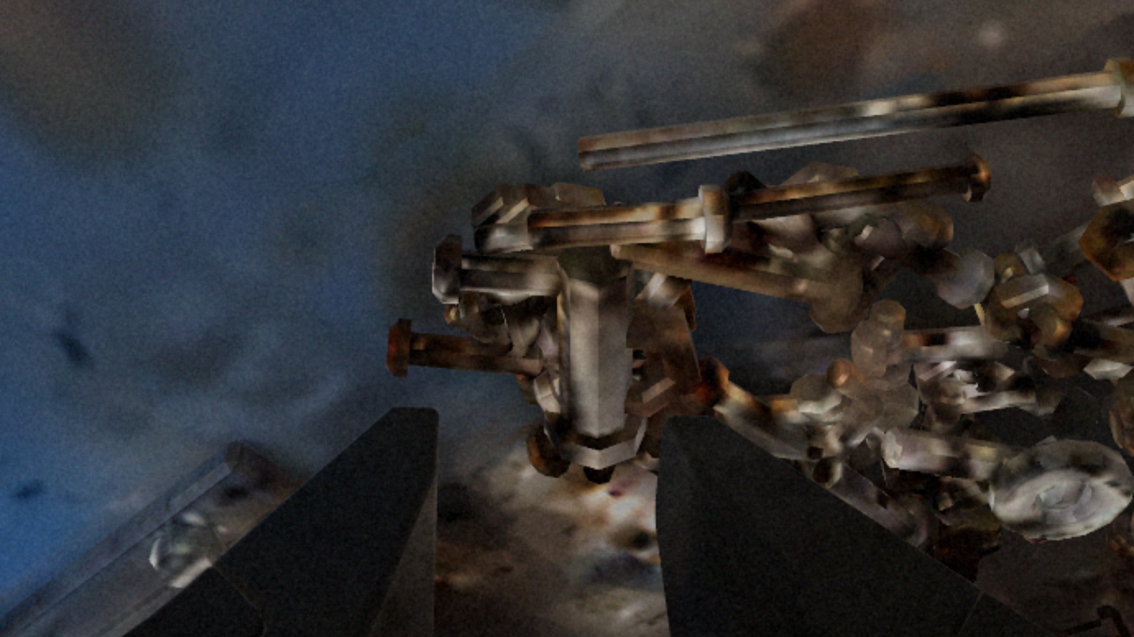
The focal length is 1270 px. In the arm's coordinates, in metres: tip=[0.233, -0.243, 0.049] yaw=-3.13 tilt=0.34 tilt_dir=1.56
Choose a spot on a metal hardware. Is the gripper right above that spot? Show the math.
Metal hardware: at (587, 430)
Spot straight below the gripper: (539, 302)
Error right in the picture ~ 0.004 m
Error up in the picture ~ -0.006 m
Picture right, in the arm's axes = (cos(yaw), sin(yaw)) = (cos(-3.13), sin(-3.13)) = (-1.000, -0.012)
Picture up, in the arm's axes = (-sin(yaw), cos(yaw)) = (0.012, -1.000)
Move = error right * picture right + error up * picture up = 0.004 * (-1.000, -0.012) + (-0.006) * (0.012, -1.000) = (-0.004, 0.006) m
Goal = tip + move = (0.233, -0.243) + (-0.004, 0.006) = (0.229, -0.237) m
Distance to move = sqrt((-0.004)**2 + 0.006**2) = 0.007 m
Lined up (within 0.02 m)? 0.007 < 0.02, so yes
